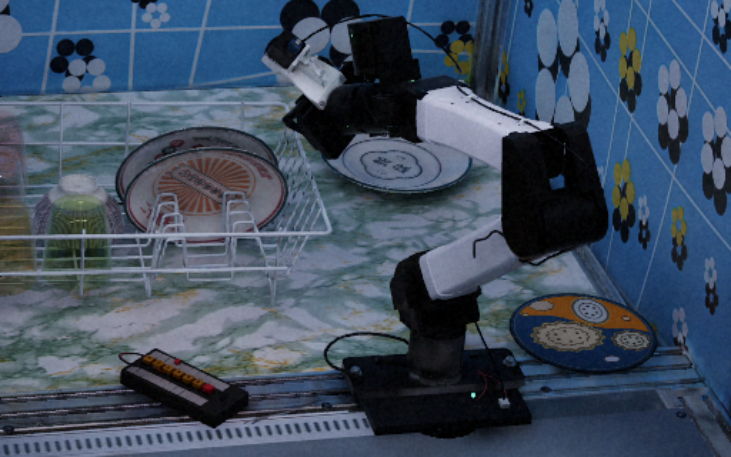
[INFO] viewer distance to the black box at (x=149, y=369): 2.79 m
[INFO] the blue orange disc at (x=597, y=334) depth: 2.99 m
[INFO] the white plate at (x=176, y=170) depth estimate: 2.98 m
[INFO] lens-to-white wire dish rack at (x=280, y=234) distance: 2.90 m
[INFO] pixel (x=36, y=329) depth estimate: 2.90 m
